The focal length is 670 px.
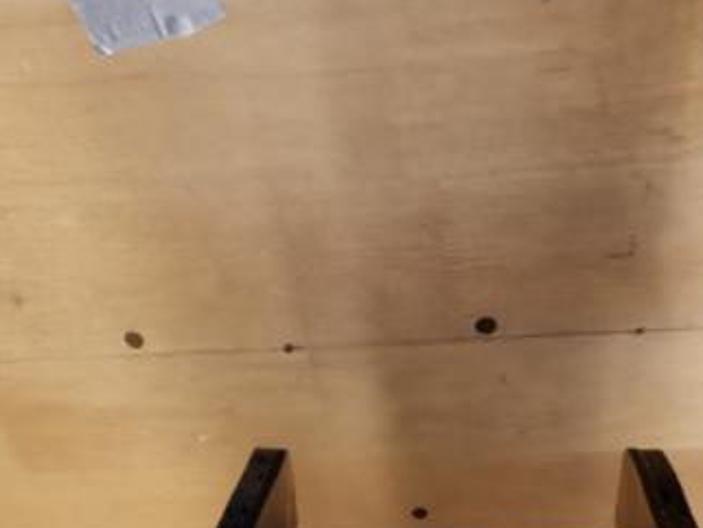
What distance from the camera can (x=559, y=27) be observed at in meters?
0.231

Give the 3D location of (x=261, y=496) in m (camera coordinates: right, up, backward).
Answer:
(-0.015, -0.042, -0.119)

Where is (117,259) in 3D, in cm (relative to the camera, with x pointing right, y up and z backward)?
(-9.4, 0.0, -30.1)

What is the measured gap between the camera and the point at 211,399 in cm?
33.5

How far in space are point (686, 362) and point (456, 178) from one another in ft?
0.461

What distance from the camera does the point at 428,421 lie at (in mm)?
326

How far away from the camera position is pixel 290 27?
245 mm

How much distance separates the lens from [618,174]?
0.825 ft

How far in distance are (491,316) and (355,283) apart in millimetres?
61

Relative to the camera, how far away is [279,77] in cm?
25.4

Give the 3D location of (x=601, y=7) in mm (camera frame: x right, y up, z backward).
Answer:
(85, 85, -226)

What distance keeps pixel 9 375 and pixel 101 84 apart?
0.517ft

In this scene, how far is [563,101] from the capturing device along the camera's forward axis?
24.2 centimetres

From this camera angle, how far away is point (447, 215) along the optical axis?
0.270 m

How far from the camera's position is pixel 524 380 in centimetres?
30.6
